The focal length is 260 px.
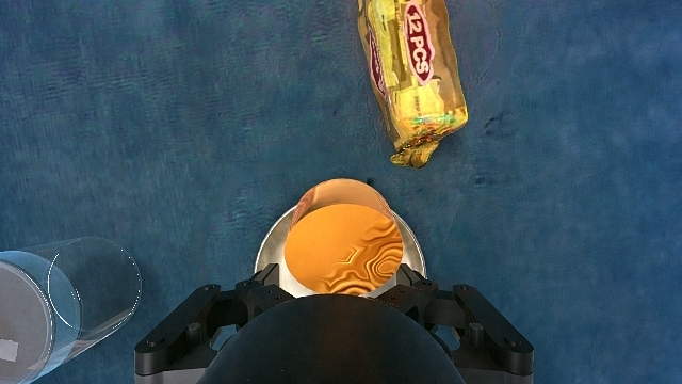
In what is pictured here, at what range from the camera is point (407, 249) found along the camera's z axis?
21.3cm

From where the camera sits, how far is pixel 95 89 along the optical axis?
215 mm

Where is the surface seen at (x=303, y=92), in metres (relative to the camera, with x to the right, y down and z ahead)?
(-0.032, -0.083, 0.215)

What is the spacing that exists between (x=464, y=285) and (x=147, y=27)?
304 mm

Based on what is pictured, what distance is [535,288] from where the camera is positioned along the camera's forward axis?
0.218 metres

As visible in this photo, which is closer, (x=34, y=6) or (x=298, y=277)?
(x=298, y=277)

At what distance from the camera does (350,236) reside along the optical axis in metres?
0.164

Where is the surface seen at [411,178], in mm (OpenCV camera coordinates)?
(60, -11, 217)

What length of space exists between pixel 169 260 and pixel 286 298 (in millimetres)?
160

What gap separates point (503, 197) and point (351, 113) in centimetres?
14.7

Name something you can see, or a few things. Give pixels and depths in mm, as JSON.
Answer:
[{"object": "clear plastic jar", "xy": [83, 261], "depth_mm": 179}, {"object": "golden snack package", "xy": [421, 35], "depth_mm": 170}]

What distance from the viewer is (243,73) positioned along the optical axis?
8.46 inches

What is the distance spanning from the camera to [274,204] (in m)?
0.217

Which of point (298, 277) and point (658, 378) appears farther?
point (658, 378)

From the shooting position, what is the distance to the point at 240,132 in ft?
0.708

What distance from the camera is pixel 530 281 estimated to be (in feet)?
0.716

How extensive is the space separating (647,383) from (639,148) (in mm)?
200
